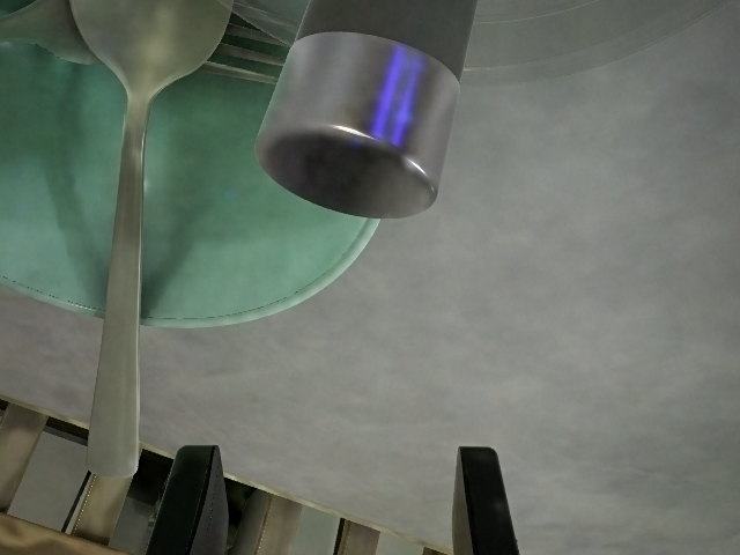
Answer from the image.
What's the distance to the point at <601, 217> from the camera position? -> 26.4 centimeters
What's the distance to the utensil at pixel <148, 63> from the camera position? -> 19.9 centimeters
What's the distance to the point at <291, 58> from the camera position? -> 6.4 centimeters
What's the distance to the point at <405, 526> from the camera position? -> 46.8 centimeters
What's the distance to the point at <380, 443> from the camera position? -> 40.0 centimeters
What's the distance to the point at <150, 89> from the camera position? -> 19.7 centimeters
